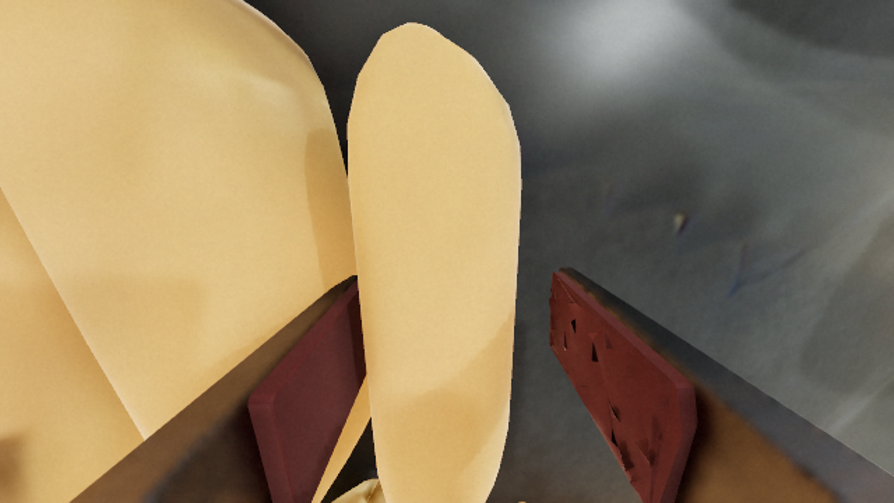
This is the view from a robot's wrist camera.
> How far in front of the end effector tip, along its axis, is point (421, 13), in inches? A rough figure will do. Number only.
1
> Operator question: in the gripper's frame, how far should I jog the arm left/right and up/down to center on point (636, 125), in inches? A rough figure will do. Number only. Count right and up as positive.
[2, 2]
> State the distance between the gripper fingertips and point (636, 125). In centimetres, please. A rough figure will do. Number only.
9
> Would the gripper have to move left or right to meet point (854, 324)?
right
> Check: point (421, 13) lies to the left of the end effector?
yes
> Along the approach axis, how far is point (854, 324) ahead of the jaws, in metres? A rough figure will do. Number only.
0.06
